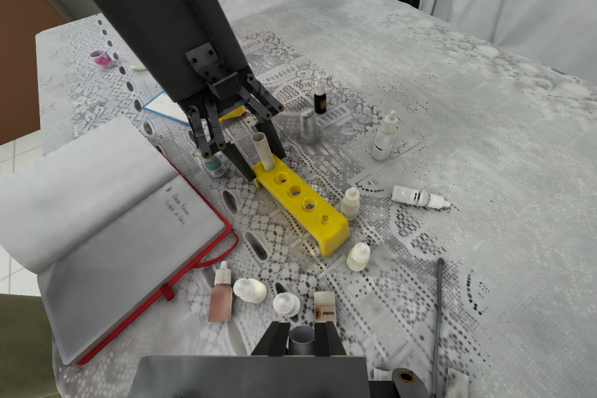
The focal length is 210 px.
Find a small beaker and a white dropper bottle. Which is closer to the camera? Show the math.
Small beaker: at (308, 118), depth ~ 33.4 cm
White dropper bottle: at (405, 193), depth ~ 29.3 cm
Depths: 29.3 < 33.4
Closer: white dropper bottle
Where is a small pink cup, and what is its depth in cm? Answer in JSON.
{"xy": [105, 61], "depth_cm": 52.5}
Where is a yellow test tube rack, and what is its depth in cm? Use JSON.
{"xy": [337, 224], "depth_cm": 24.7}
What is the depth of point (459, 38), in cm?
51.0
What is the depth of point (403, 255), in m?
0.275
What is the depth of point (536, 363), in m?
0.216
